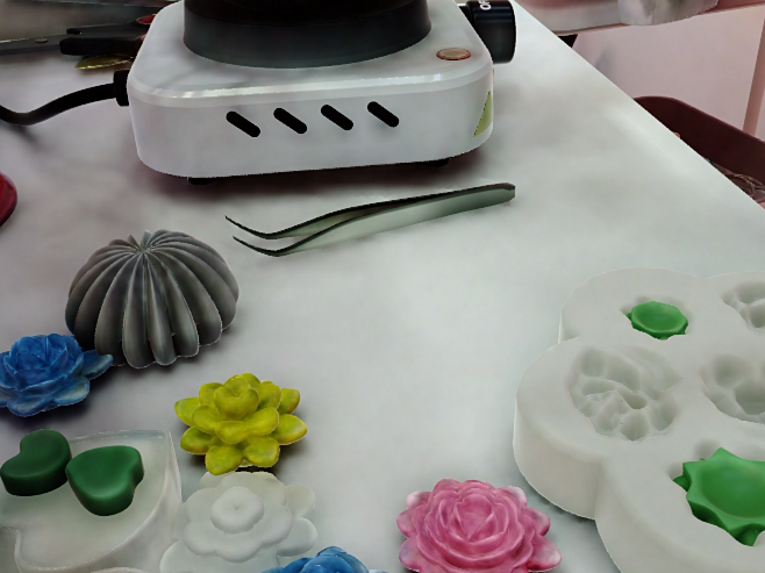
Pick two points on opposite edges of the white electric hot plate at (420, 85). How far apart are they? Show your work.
Real size: about 16.0 cm
Edges: (114, 90), (492, 67)
Size in pixels = sqrt((492 - 114)^2 + (90 - 67)^2) = 379 px
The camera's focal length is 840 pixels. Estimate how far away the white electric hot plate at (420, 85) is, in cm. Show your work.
Depth = focal length * real size / size in pixels = 840 * 16.0 / 379 = 35.5 cm
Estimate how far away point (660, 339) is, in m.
0.233
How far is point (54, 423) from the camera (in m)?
0.241
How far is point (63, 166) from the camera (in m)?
0.389
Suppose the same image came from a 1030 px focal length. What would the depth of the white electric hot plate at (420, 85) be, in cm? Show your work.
Depth = focal length * real size / size in pixels = 1030 * 16.0 / 379 = 43.5 cm
